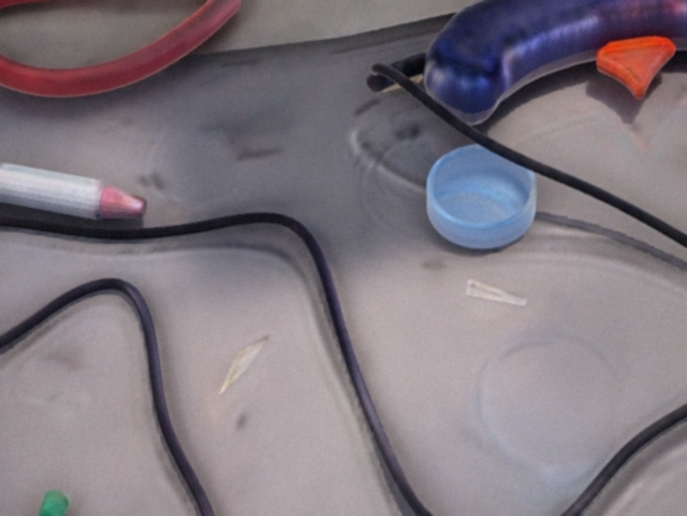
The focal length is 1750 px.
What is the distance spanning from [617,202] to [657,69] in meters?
0.056

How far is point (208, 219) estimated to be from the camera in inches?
20.53

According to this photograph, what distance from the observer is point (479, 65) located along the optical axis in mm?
526

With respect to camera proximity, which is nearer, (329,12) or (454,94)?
(454,94)

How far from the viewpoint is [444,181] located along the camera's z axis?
0.529 m

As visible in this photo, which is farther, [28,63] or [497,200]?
[28,63]

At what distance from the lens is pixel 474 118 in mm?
533

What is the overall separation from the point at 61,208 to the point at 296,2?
0.111 meters

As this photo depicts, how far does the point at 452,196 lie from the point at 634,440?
9.9 cm

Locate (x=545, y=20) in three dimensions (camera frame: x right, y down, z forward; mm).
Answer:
(62, -72, 537)

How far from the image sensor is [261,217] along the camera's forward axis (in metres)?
0.518

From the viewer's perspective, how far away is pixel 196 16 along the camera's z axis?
558 mm

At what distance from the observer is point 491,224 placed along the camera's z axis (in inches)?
19.93

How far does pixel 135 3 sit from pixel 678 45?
0.177 m

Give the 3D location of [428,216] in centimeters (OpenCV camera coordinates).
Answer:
(2.5, -1.2, 52.1)

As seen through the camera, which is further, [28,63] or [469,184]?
[28,63]

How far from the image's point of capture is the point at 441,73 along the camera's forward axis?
1.738ft
